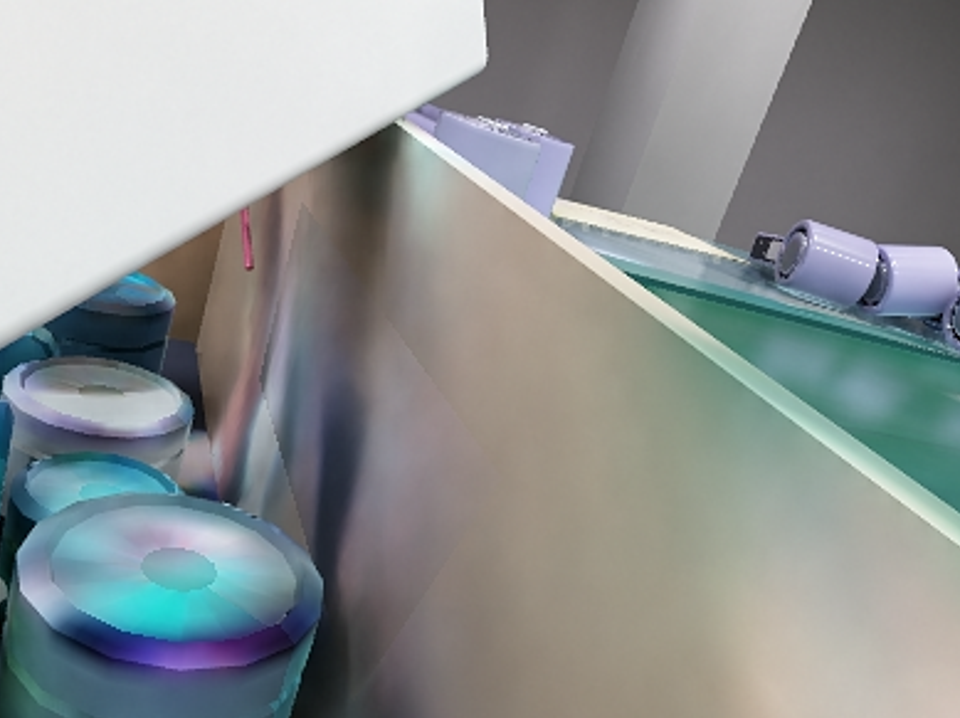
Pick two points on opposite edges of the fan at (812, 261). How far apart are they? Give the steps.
Real size: about 5.5 cm
Endpoints: (802, 293), (825, 224)
Apparent size = sqrt((825 - 802)^2 + (293 - 224)^2) = 73 px
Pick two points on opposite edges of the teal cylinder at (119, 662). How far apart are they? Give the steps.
Real size: about 2.6 cm
Endpoints: (0, 641), (295, 693)
Apparent size = sqrt((295 - 0)^2 + (693 - 641)^2) = 300 px
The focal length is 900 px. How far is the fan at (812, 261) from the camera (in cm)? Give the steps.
Depth = focal length * real size / apparent size = 900 * 5.5 / 73 = 67.8 cm
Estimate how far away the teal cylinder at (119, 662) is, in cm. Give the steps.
Depth = focal length * real size / apparent size = 900 * 2.6 / 300 = 7.8 cm
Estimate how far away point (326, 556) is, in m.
0.10
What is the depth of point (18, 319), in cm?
6.8
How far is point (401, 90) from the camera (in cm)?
11.0
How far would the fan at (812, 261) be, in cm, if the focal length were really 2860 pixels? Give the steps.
Depth = focal length * real size / apparent size = 2860 * 5.5 / 73 = 215.5 cm
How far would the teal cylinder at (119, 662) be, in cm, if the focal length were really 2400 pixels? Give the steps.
Depth = focal length * real size / apparent size = 2400 * 2.6 / 300 = 20.8 cm
